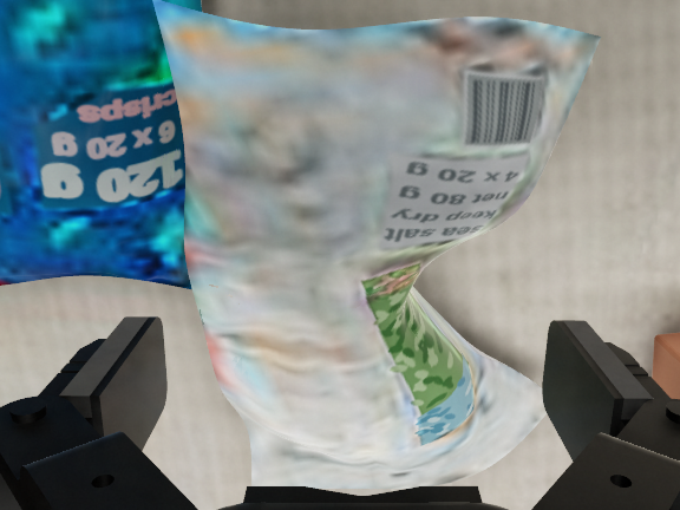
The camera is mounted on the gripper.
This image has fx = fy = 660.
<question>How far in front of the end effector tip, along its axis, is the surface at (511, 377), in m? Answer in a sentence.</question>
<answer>The remaining forward travel before the fingers are even with the surface at (511, 377) is 0.074 m.</answer>
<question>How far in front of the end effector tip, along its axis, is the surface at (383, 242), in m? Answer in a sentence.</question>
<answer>The remaining forward travel before the fingers are even with the surface at (383, 242) is 0.016 m.</answer>
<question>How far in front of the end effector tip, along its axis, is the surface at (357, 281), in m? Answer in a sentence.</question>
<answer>The remaining forward travel before the fingers are even with the surface at (357, 281) is 0.018 m.</answer>
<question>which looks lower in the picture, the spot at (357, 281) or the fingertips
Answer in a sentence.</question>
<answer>The fingertips are lower in the picture.</answer>
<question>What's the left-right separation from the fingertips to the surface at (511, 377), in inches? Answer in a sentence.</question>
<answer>For the fingers to line up with the surface at (511, 377), the hand should shift 2.2 in right.</answer>
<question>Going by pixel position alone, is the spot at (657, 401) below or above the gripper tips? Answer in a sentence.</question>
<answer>In the shot, the spot at (657, 401) is below the gripper tips.</answer>
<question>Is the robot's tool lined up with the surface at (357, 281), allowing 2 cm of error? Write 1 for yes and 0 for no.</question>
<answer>1</answer>
